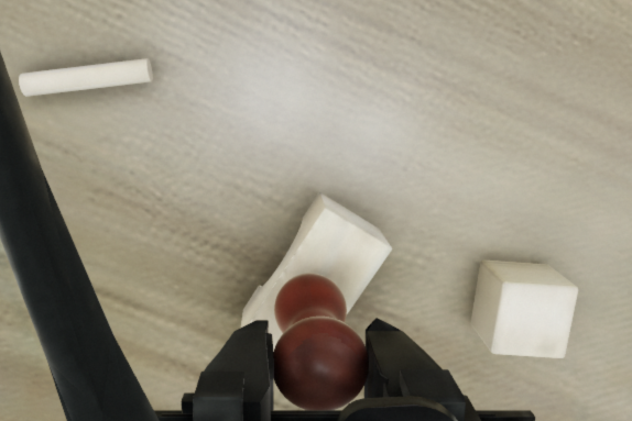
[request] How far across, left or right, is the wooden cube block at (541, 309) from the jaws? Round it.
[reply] Right: 9 centimetres
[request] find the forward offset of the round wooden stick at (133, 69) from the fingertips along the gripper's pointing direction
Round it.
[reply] 6 centimetres
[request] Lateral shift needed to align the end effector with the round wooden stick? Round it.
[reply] Left: 7 centimetres
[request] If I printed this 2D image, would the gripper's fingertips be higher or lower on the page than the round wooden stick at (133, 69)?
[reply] Lower
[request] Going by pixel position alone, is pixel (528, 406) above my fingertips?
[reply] No
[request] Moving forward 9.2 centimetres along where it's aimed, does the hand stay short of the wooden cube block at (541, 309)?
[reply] No
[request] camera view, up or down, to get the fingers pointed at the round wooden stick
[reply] Up
